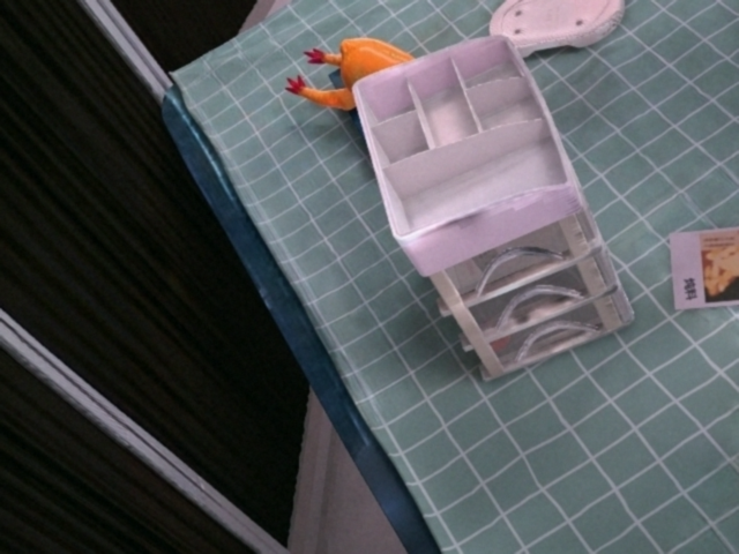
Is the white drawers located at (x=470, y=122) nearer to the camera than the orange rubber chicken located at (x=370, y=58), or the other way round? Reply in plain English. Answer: The white drawers is nearer the lens.
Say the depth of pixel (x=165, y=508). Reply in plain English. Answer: The camera is 1.44 m from pixel (x=165, y=508).
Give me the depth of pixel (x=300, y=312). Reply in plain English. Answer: I'd say 1.28 m.
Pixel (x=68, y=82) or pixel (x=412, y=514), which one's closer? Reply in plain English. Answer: Pixel (x=412, y=514) is in front.
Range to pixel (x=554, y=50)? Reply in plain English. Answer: Somewhere near 1.35 m.
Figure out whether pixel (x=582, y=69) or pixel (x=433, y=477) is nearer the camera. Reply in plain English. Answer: It's pixel (x=433, y=477).
